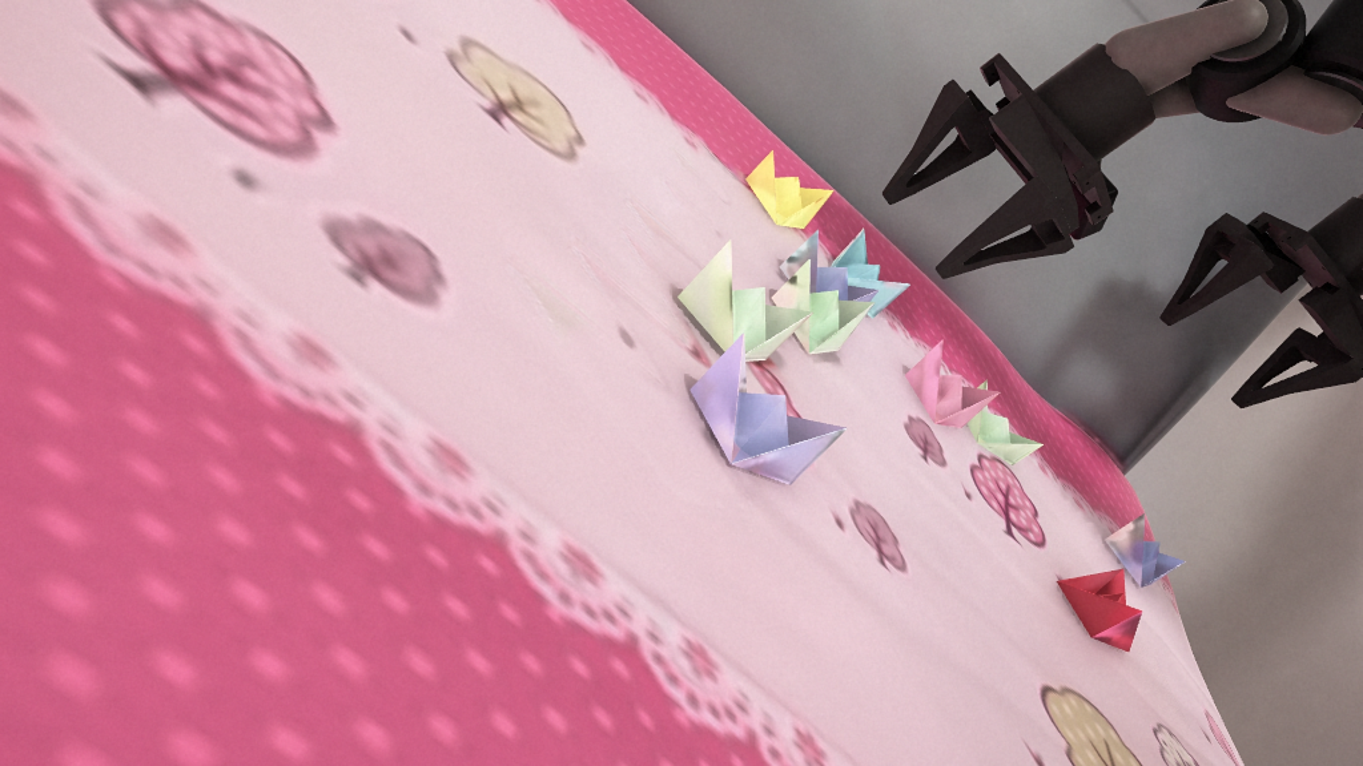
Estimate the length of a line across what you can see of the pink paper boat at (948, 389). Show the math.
Actual size ≈ 4.8 cm
Edges: (921, 359), (974, 416)
Size in pixels = √((974 - 921)² + (416 - 359)²) = 78 px
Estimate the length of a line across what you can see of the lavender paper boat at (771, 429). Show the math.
Actual size ≈ 5.2 cm
Edges: (707, 371), (810, 465)
Size in pixels = √((810 - 707)² + (465 - 371)²) = 139 px
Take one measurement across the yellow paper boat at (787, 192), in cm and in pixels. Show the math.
Actual size ≈ 4.9 cm
Edges: (756, 168), (814, 214)
Size in pixels = √((814 - 756)² + (214 - 168)²) = 74 px
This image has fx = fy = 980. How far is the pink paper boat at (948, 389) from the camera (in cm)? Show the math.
Depth = focal length · actual size / size in pixels = 980 · 4.8 / 78 = 60.3 cm
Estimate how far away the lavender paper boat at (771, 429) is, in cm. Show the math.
Depth = focal length · actual size / size in pixels = 980 · 5.2 / 139 = 36.7 cm
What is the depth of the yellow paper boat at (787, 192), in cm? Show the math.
Depth = focal length · actual size / size in pixels = 980 · 4.9 / 74 = 64.9 cm
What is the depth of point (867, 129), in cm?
75.6
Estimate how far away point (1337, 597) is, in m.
1.107
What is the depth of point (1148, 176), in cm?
79.0
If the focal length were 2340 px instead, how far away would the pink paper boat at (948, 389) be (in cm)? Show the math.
Depth = focal length · actual size / size in pixels = 2340 · 4.8 / 78 = 144.0 cm
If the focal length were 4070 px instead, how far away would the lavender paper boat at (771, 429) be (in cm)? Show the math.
Depth = focal length · actual size / size in pixels = 4070 · 5.2 / 139 = 152.3 cm
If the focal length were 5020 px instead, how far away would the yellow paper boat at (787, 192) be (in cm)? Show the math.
Depth = focal length · actual size / size in pixels = 5020 · 4.9 / 74 = 332.4 cm
